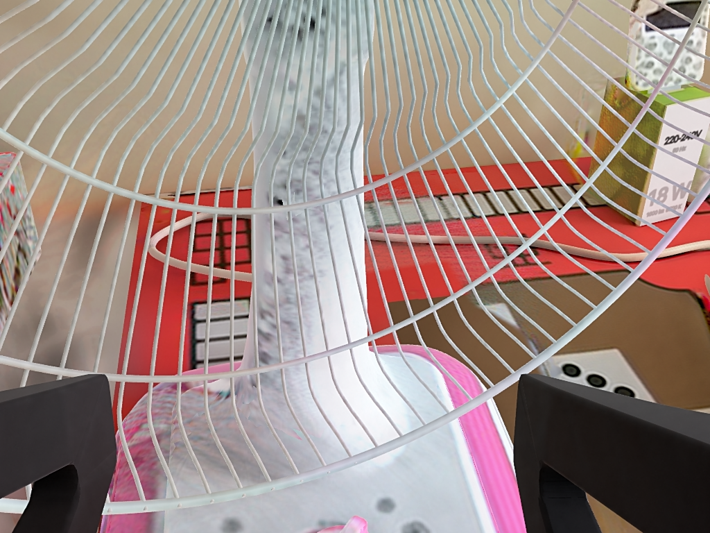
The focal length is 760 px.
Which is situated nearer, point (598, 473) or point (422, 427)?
point (598, 473)

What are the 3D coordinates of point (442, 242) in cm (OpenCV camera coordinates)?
(7.9, -2.2, 68.4)

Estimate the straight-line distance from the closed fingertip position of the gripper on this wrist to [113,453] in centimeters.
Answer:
3.0

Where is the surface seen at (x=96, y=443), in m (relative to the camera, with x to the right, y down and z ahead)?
(-0.035, 0.024, 0.102)

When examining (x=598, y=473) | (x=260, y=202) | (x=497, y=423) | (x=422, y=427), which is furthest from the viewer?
(x=497, y=423)

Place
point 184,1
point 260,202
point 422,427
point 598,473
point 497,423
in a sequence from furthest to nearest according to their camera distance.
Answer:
1. point 497,423
2. point 260,202
3. point 422,427
4. point 184,1
5. point 598,473

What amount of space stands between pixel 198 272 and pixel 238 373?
14.43 inches

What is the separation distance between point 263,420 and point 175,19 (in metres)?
0.257

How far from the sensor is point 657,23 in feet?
2.136

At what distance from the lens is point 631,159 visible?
330 mm

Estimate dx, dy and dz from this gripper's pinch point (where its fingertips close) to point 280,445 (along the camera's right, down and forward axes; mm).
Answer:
(-20, 40, 151)

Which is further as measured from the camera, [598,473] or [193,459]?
[193,459]

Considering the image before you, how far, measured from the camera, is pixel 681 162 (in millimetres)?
691

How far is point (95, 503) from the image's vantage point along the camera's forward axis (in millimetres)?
102

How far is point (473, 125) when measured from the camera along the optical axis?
29.7 centimetres

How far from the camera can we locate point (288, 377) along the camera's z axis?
0.400 meters

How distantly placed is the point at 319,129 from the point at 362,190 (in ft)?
0.123

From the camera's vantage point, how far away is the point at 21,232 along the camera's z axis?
0.702m

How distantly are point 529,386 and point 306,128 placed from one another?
0.165m

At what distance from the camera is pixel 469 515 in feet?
1.249

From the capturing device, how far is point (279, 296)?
369 millimetres

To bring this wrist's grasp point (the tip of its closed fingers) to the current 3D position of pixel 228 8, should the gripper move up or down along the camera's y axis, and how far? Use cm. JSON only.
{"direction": "up", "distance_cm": 9.5}

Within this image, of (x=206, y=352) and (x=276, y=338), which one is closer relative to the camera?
(x=206, y=352)

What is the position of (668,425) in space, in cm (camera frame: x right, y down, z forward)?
(2.6, 1.3, 6.3)

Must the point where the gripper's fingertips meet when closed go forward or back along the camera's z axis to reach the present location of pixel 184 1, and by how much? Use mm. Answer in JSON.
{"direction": "forward", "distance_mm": 98}

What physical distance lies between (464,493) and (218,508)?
126mm

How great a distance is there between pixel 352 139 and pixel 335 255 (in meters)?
0.062
